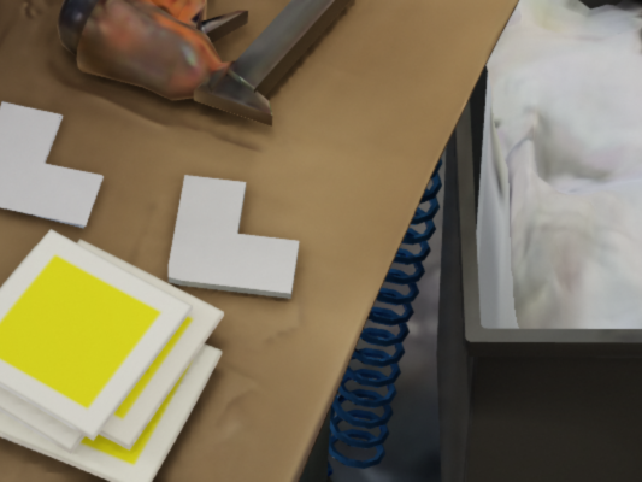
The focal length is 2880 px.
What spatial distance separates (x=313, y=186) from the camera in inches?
70.06

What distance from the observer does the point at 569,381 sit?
2.049 m

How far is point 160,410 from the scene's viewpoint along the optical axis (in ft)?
5.446

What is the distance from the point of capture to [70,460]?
5.383 ft

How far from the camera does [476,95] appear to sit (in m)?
2.347

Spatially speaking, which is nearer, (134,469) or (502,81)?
(134,469)

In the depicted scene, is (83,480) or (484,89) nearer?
(83,480)

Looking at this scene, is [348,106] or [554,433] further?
[554,433]

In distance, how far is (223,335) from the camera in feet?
5.639

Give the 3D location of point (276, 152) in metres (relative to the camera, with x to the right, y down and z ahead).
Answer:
(-0.028, -0.055, 1.792)

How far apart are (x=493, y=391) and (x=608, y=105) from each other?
240mm

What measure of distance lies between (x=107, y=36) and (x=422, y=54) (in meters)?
0.204

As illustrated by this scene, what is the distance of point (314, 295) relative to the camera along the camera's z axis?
1.737m

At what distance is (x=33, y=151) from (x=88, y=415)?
0.705ft

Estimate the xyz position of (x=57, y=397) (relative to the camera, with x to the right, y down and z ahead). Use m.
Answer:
(-0.151, 0.089, 1.642)

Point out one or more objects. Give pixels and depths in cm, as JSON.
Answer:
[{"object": "blue coiled hose", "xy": [366, 356], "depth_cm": 249.9}]

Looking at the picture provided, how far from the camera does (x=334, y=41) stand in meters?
1.843

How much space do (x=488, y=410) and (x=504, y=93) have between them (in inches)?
9.56
